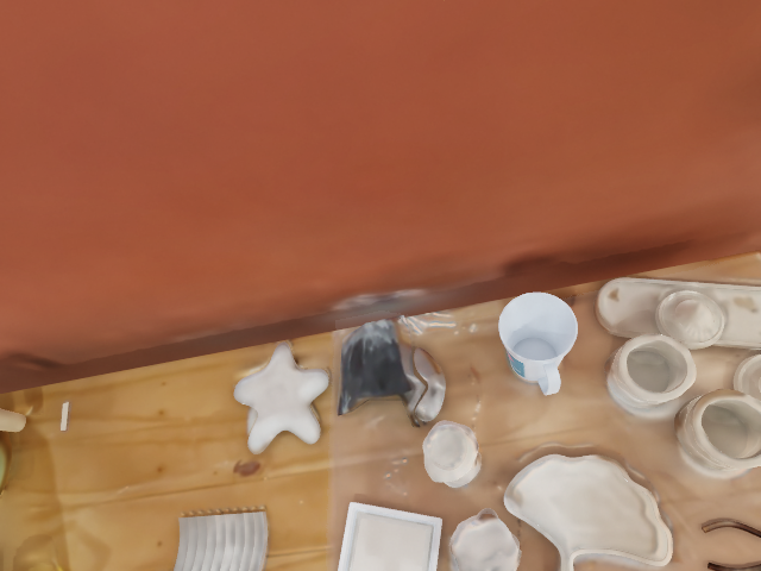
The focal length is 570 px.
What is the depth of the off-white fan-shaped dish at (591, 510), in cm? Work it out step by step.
Actual size ≈ 15.3 cm
Endpoints: (515, 515), (657, 507)
Size in the image = sqrt((657 - 515)^2 + (515 - 507)^2) = 142 px
Distance from the camera = focal length * actual size / size in the image = 570 * 15.3 / 142 = 61.4 cm
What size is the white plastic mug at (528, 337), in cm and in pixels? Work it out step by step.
Actual size ≈ 8.2 cm
Endpoints: (498, 327), (569, 351)
Size in the image = sqrt((569 - 498)^2 + (351 - 327)^2) = 75 px
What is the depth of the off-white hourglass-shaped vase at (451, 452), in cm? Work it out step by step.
Actual size ≈ 5.7 cm
Endpoints: (424, 456), (477, 450)
Size in the image = sqrt((477 - 424)^2 + (456 - 450)^2) = 53 px
Distance from the camera = focal length * actual size / size in the image = 570 * 5.7 / 53 = 61.3 cm
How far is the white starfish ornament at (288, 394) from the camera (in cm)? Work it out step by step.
Actual size ≈ 11.9 cm
Endpoints: (242, 403), (326, 387)
Size in the image = sqrt((326 - 242)^2 + (403 - 387)^2) = 86 px
Distance from the camera = focal length * actual size / size in the image = 570 * 11.9 / 86 = 78.9 cm
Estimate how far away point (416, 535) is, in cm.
66.8
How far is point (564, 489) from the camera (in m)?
0.65
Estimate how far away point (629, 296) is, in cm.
72.4
